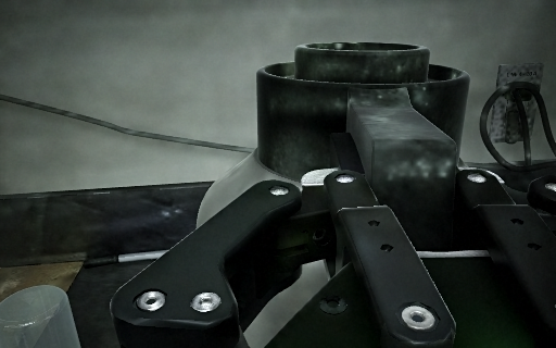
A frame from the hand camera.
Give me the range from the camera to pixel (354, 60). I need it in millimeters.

189 mm.

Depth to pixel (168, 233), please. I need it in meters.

Somewhere near 0.674 m.

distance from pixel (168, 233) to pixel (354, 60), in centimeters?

Best guess: 53.7 cm.

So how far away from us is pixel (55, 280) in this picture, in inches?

About 24.7 in.

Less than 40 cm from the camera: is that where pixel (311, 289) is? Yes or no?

yes

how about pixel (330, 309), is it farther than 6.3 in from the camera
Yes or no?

no

